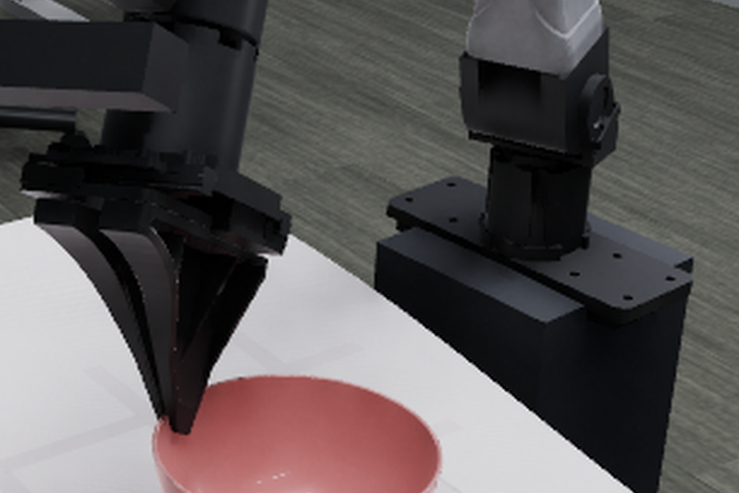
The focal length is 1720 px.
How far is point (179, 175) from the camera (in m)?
0.635
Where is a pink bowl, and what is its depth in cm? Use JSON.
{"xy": [269, 491], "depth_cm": 74.4}
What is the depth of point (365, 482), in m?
0.734
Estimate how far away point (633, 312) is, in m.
1.008
